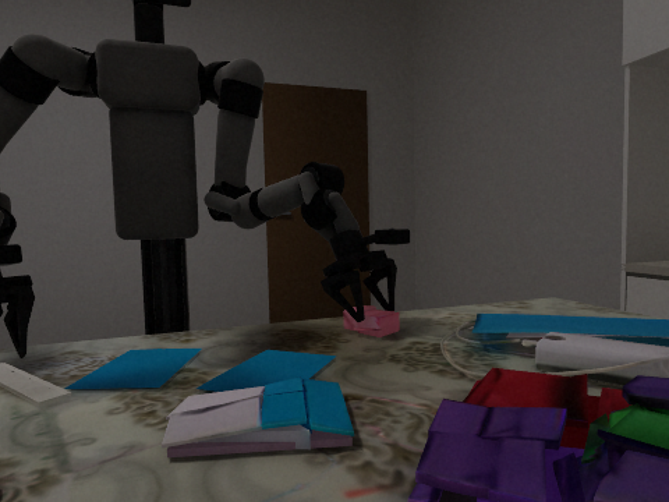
### So which is further, point (657, 410) or the blue paper sheet at (131, 361)? Reply in plain English.
Probably the blue paper sheet at (131, 361).

### Could you tell me how far apart the blue paper sheet at (131, 361) and point (222, 424) really are? No need to be exact. Reply in plain English.
Around 0.28 metres, point to point.

### How much is the distance from point (339, 438) to point (225, 181)? No need to be exact. Reply in plain English.
Estimated: 0.69 metres.

